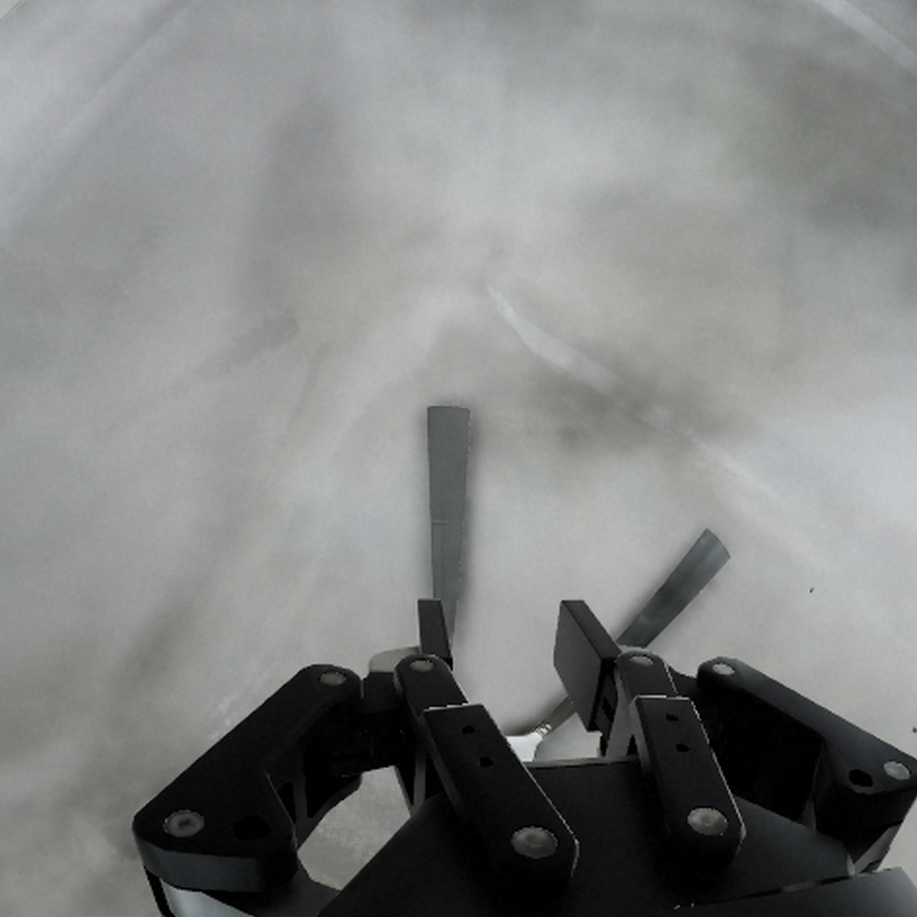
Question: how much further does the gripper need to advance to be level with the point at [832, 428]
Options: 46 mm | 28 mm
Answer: 46 mm

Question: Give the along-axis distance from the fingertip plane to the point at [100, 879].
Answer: 13 mm

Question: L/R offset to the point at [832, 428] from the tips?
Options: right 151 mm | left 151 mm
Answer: right 151 mm

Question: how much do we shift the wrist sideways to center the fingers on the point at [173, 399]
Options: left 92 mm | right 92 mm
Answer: left 92 mm

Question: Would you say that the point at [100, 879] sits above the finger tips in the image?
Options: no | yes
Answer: no

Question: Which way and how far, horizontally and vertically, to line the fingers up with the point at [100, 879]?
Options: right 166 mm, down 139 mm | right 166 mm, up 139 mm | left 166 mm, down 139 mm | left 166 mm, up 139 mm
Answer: left 166 mm, down 139 mm

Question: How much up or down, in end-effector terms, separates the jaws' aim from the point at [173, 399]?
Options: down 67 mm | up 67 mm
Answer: up 67 mm

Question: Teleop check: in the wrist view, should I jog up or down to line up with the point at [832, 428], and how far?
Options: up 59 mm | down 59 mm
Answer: up 59 mm

